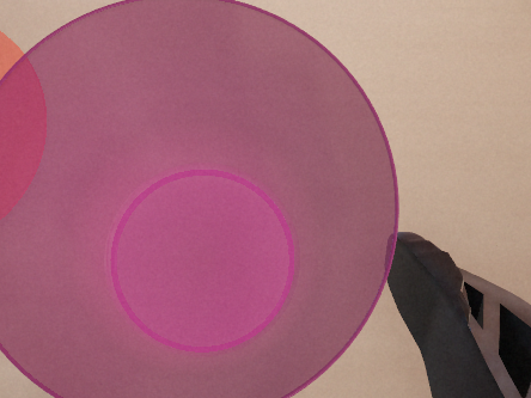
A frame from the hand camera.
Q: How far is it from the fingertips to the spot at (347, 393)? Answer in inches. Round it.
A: Roughly 3 inches.
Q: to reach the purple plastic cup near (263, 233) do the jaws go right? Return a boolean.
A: True
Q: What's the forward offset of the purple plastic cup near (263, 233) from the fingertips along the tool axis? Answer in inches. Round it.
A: Roughly 2 inches.
